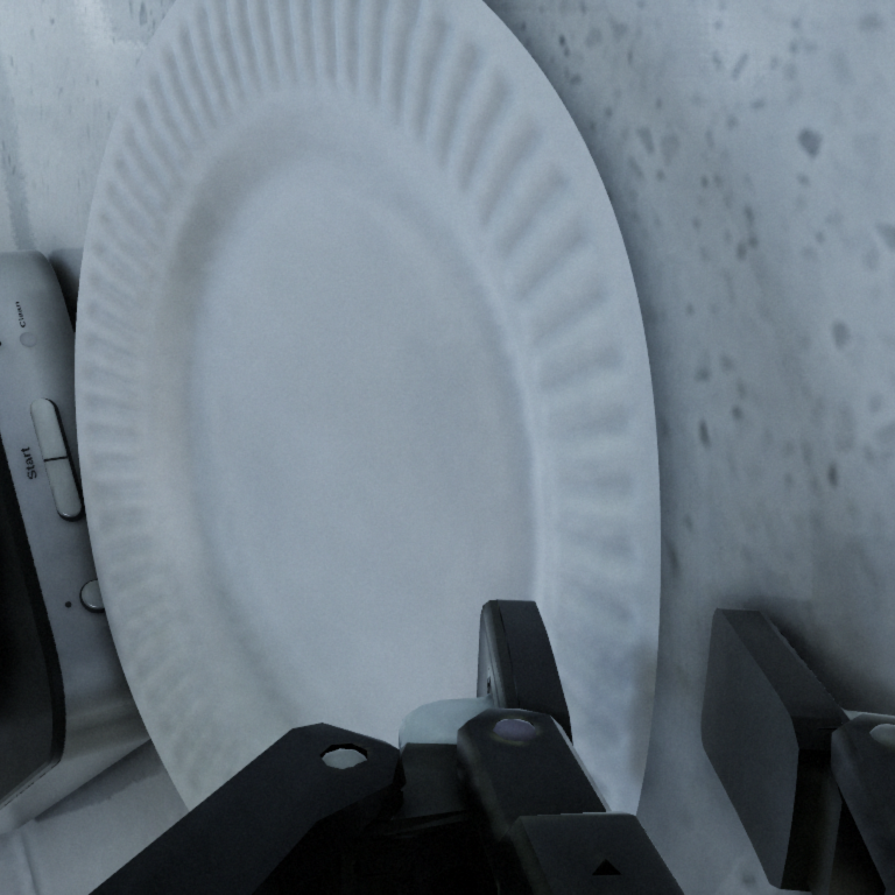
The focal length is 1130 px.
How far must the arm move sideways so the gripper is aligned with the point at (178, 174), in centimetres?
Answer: 8.0 centimetres to the left
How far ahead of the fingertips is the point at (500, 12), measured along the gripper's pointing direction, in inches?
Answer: 1.9 inches
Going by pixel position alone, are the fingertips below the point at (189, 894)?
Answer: no
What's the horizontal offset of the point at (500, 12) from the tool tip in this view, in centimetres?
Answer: 1.2 centimetres to the left
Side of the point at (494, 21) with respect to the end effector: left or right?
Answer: left
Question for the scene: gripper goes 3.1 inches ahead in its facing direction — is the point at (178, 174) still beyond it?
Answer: yes
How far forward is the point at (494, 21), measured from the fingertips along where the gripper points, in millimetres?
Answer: 30 millimetres
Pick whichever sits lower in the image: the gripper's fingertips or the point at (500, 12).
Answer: the gripper's fingertips
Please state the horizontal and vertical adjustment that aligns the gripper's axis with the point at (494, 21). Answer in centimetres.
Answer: 1.5 centimetres to the left / 9.1 centimetres up
